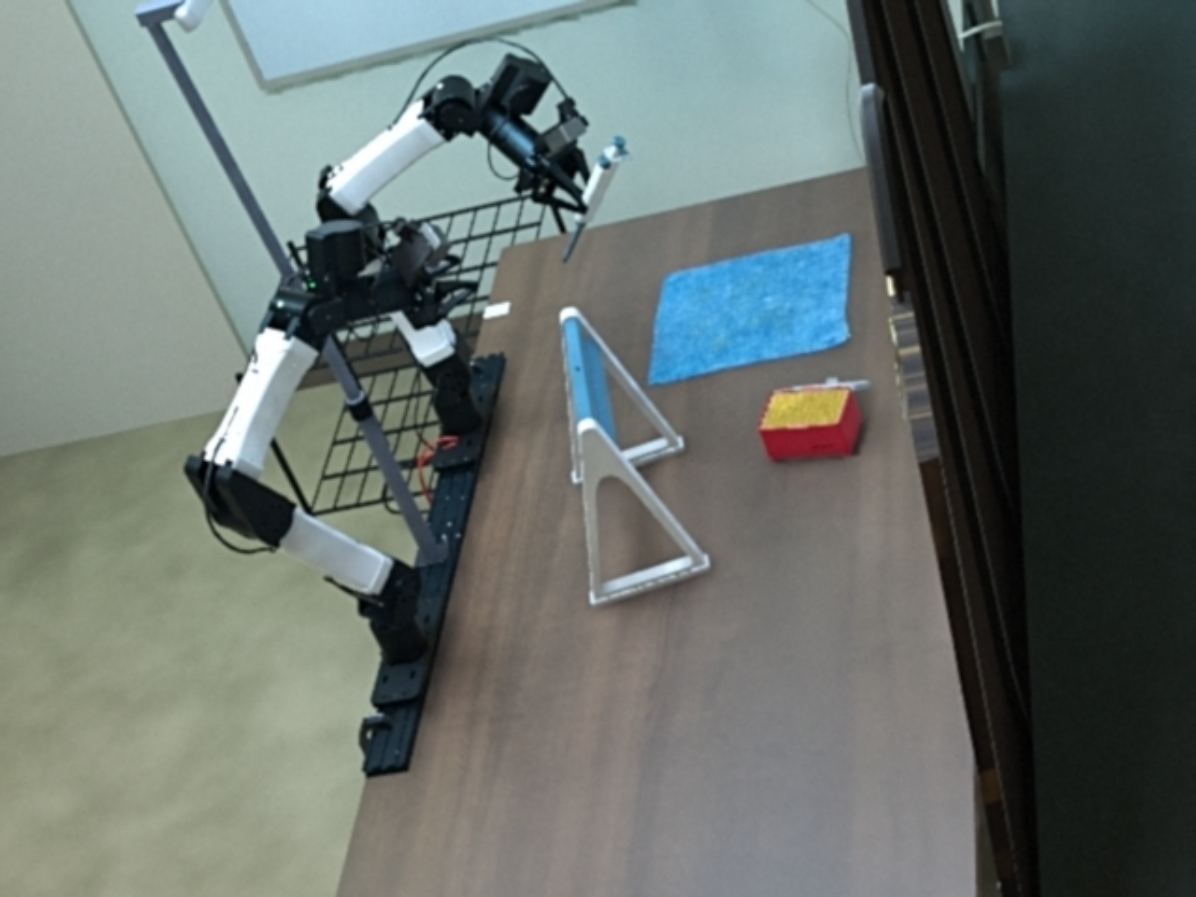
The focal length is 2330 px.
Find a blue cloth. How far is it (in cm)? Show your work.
Location: (802, 314)
Edges: (654, 331), (848, 289)
Size in pixels = √((848 - 654)² + (331 - 289)²) = 198 px
True size ≈ 30.9 cm
Distance from the camera = focal length × true size / size in pixels = 2330 × 30.9 / 198 = 363.6 cm
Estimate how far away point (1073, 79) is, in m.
3.86
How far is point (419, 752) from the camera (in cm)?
303.1
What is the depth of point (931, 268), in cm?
280.9
